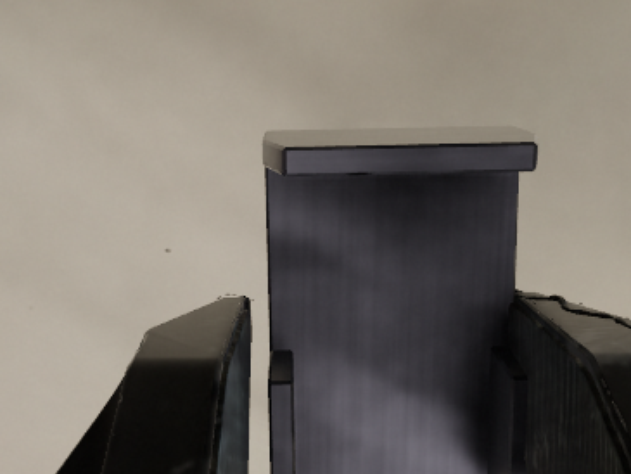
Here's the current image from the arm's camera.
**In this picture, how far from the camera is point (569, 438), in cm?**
7.9 centimeters

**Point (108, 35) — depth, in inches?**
8.3 inches

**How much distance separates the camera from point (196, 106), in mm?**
216 millimeters

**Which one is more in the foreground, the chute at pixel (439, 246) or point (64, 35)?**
the chute at pixel (439, 246)

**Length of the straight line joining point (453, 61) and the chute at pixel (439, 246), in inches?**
4.2 inches

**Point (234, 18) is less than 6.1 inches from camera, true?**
no

